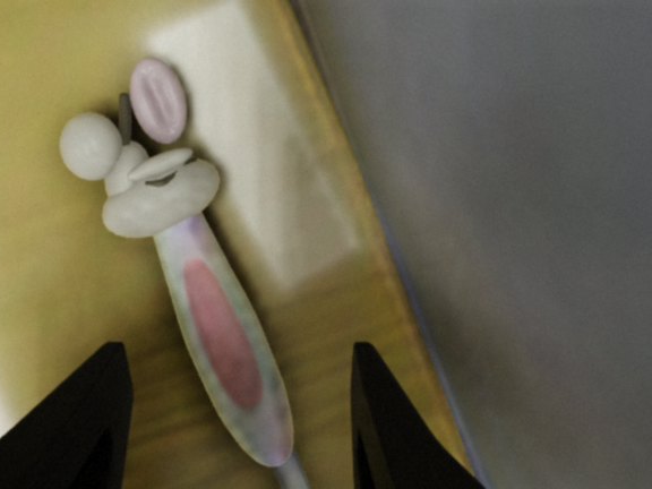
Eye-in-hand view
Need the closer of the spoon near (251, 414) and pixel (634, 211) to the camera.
pixel (634, 211)

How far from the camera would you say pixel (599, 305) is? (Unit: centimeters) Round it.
10 cm

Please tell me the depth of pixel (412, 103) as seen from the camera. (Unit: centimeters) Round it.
13 cm

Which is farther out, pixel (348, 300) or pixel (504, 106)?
pixel (348, 300)

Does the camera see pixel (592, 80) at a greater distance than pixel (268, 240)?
no

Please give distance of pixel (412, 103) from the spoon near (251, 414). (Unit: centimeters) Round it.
8 cm

